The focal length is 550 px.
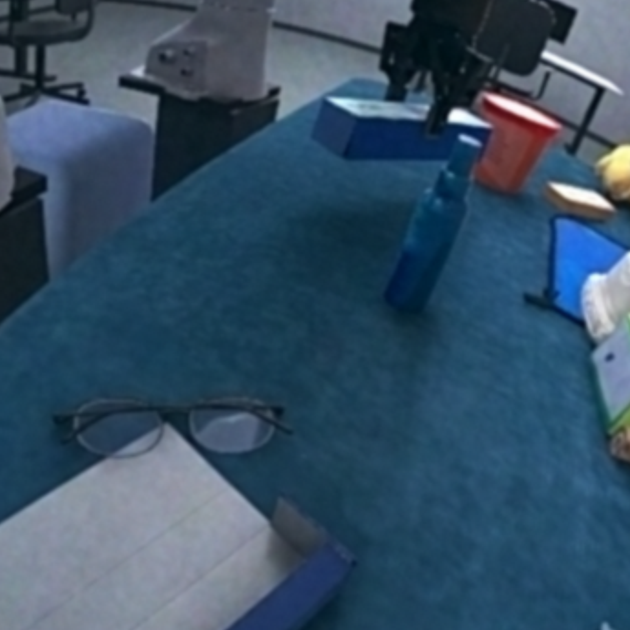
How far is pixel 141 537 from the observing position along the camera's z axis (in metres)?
0.249

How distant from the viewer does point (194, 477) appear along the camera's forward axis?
0.285 meters

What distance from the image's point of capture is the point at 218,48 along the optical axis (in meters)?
0.734

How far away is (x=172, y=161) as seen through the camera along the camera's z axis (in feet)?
2.815

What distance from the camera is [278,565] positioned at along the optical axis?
25.4 centimetres

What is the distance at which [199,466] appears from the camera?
292 mm

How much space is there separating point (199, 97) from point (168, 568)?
2.267 ft

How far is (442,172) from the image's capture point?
39.1cm

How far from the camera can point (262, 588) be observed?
0.242 meters

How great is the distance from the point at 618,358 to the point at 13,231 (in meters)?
0.550

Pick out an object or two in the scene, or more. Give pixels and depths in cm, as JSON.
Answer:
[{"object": "eyeglasses", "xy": [134, 437], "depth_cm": 29.5}]

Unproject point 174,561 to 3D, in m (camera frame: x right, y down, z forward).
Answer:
(-0.069, 0.117, 0.243)

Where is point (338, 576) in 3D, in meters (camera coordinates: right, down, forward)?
(0.010, 0.116, 0.227)

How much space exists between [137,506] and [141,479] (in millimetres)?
17

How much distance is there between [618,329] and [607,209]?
46.1 centimetres
